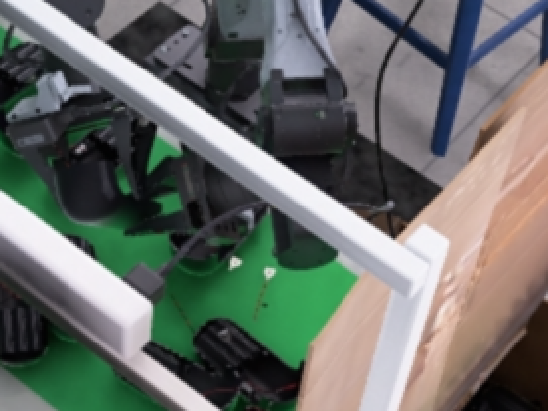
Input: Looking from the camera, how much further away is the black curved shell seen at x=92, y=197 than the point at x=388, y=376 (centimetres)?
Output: 41
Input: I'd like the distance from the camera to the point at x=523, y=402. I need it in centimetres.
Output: 227
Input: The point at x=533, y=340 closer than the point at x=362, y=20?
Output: yep
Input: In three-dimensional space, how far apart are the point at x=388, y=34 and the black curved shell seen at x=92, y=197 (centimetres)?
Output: 162
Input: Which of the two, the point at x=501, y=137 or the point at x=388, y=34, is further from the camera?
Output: point at x=388, y=34
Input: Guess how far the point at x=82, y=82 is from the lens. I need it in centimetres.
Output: 141
